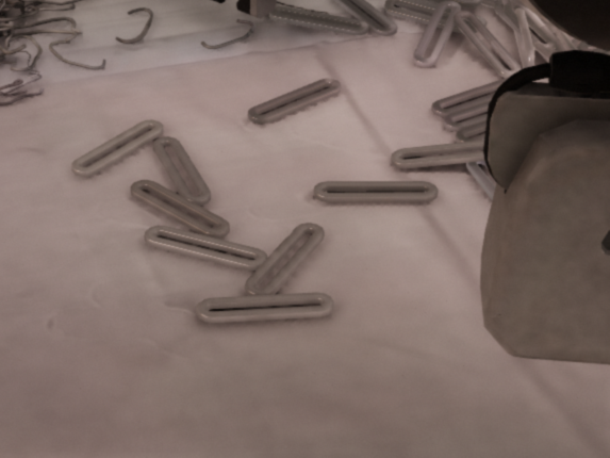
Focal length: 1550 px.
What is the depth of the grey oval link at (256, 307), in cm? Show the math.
Physical size ≈ 6.0 cm
Edges: (196, 311), (334, 303)
Size in the image = sqrt((334 - 196)^2 + (311 - 303)^2) = 138 px
Distance = focal length * physical size / size in the image = 1550 * 6.0 / 138 = 67.4 cm
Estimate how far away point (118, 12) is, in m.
0.909
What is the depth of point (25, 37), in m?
0.881
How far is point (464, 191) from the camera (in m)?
0.749
